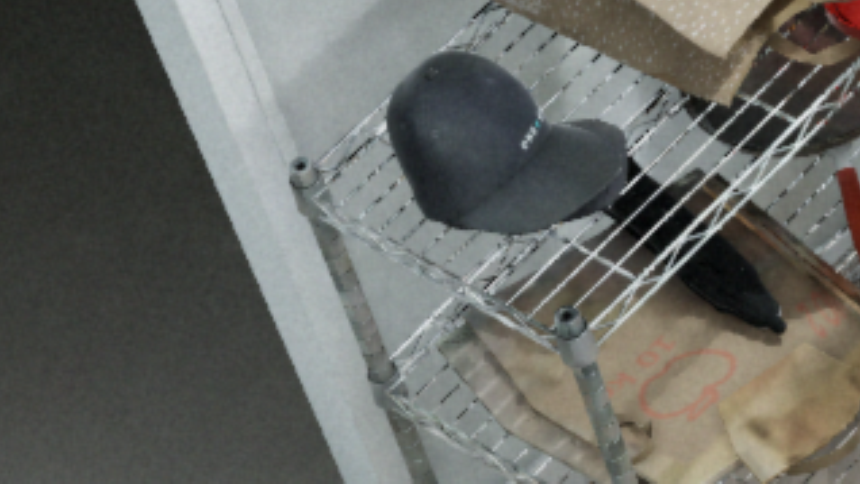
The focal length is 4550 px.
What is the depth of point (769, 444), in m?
4.558
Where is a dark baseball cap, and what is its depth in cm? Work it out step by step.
Position in the image: (517, 179)
Opposite edges: (441, 221), (532, 96)
Size in the image = √((532 - 441)² + (221 - 96)²) = 155 px
True size ≈ 15.1 cm
Depth = focal length · true size / size in the image = 4550 · 15.1 / 155 = 443.3 cm
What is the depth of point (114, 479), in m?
5.749
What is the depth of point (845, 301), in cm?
465.4
